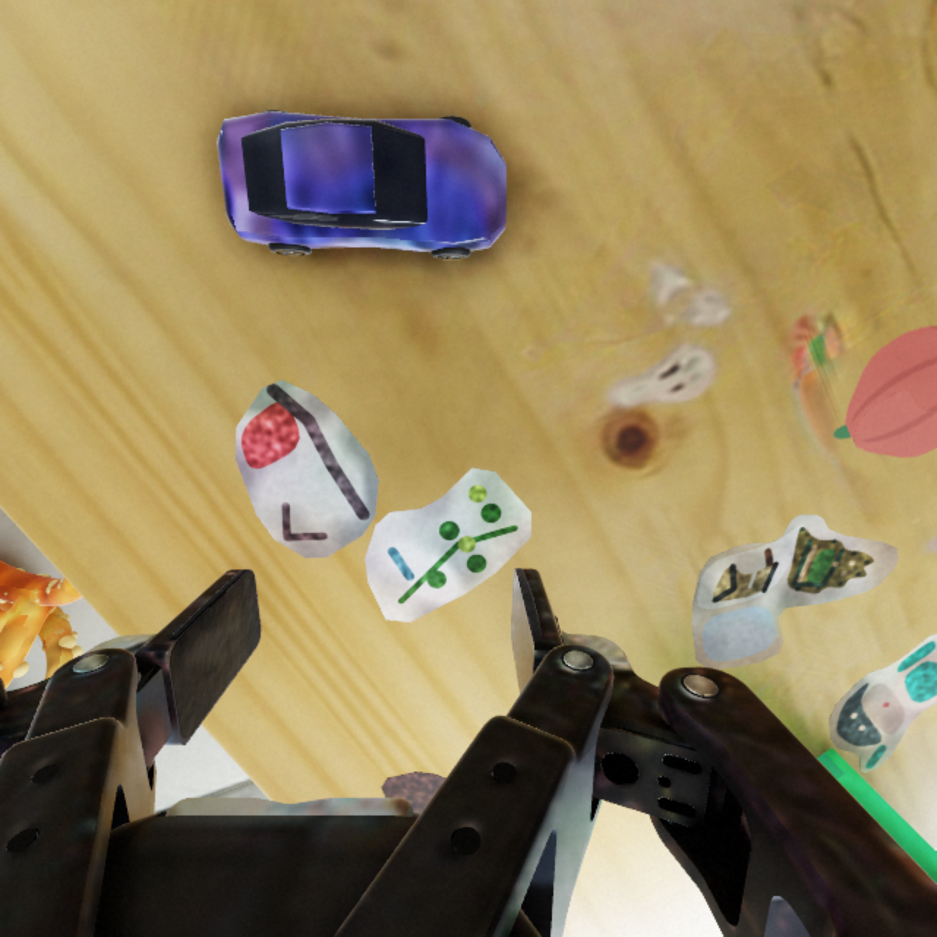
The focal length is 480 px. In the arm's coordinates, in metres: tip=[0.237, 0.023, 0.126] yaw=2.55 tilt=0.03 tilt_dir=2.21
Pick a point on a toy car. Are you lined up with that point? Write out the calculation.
Toy car: pixel (297, 157)
Going straight down, the gripper lands at: (400, 546)
Error right in the image: about -0.020 m
Error up in the image: about 0.112 m
Image right, in the arm's axes = (cos(yaw), sin(yaw)) = (cos(2.55), sin(2.55)) = (-0.830, 0.558)
Image up, in the arm's axes = (-sin(yaw), cos(yaw)) = (-0.558, -0.830)
Move = error right * image right + error up * image up = -0.020 * (-0.830, 0.558) + 0.112 * (-0.558, -0.830) = (-0.046, -0.104) m
Target = tip + move = (0.237, 0.023) + (-0.046, -0.104) = (0.191, -0.081) m
Length of the move = sqrt((-0.046)^2 + (-0.104)^2) = 0.114 m
Lined up (within 0.02 m)? 0.114 >= 0.02, so no
